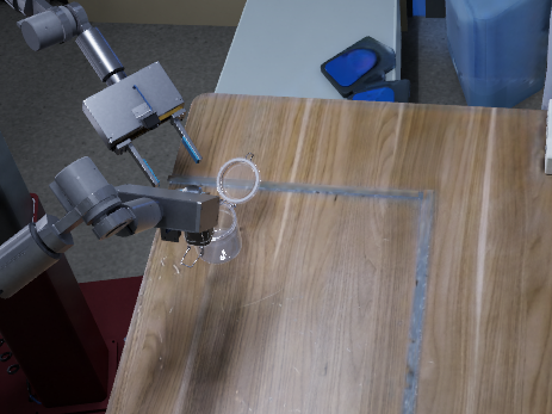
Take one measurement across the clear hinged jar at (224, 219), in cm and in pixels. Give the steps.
Physical size ≈ 19.6 cm
Edges: (207, 262), (253, 154)
Apparent size = √((253 − 207)² + (262 − 154)²) = 117 px
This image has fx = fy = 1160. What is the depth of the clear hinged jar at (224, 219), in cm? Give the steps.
Distance = focal length × physical size / apparent size = 1160 × 19.6 / 117 = 194.3 cm
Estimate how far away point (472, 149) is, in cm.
206.4
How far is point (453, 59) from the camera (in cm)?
338.4
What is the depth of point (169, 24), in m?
3.573
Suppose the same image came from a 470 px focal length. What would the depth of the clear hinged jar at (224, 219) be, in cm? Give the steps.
Distance = focal length × physical size / apparent size = 470 × 19.6 / 117 = 78.7 cm
